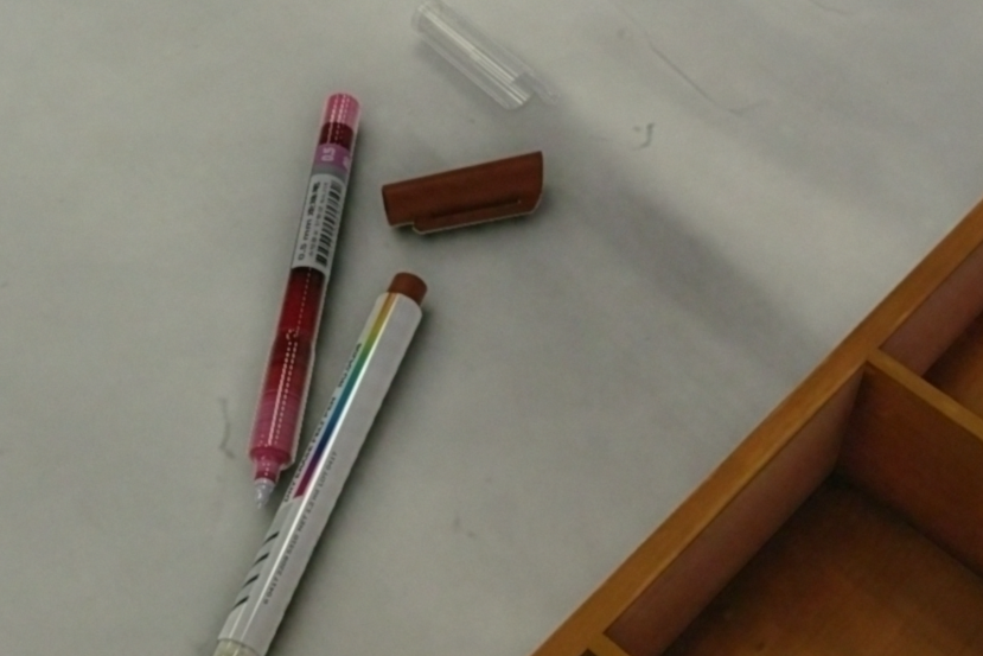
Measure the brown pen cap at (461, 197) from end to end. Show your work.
Actual span ≈ 4.0 cm
Edge pixels: (385, 214), (542, 179)
Apparent span = sqrt((542 - 385)^2 + (214 - 179)^2) = 161 px
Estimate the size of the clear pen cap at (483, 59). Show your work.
Actual span ≈ 4.0 cm
Edge pixels: (418, 5), (528, 97)
Apparent span = sqrt((528 - 418)^2 + (97 - 5)^2) = 143 px
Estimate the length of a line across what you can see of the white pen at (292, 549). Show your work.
Actual span ≈ 1.0 cm
Edge pixels: (265, 537), (309, 558)
Apparent span = sqrt((309 - 265)^2 + (558 - 537)^2) = 49 px
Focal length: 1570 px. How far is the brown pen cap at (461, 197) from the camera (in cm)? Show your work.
Distance = focal length * actual span / apparent span = 1570 * 4.0 / 161 = 39.0 cm
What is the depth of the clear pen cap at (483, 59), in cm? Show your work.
Distance = focal length * actual span / apparent span = 1570 * 4.0 / 143 = 43.9 cm
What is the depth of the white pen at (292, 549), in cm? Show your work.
Distance = focal length * actual span / apparent span = 1570 * 1.0 / 49 = 32.0 cm
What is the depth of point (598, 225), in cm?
40.0
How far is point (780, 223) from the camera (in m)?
0.401
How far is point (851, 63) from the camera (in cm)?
43.7
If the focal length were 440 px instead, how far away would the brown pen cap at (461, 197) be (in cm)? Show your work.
Distance = focal length * actual span / apparent span = 440 * 4.0 / 161 = 10.9 cm
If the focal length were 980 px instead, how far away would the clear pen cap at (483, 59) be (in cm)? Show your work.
Distance = focal length * actual span / apparent span = 980 * 4.0 / 143 = 27.4 cm
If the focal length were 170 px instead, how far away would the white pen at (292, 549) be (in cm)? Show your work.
Distance = focal length * actual span / apparent span = 170 * 1.0 / 49 = 3.5 cm
